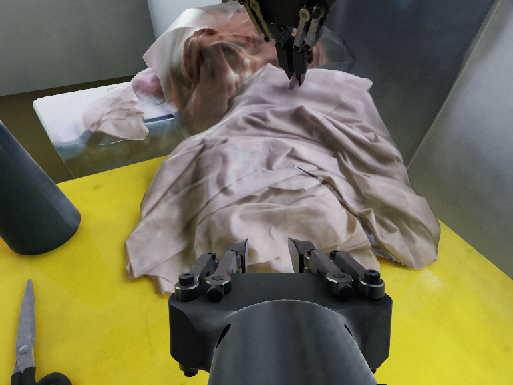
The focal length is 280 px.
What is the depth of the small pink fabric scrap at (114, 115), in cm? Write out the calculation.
Actual size ≈ 11.0 cm
Endpoints: (77, 121), (143, 111)
Size in pixels = √((143 − 77)² + (121 − 111)²) = 67 px
Distance from the camera = focal length × actual size / size in pixels = 280 × 11.0 / 67 = 46.0 cm
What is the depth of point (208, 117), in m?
0.457
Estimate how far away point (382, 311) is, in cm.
10.6
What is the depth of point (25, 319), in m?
0.247
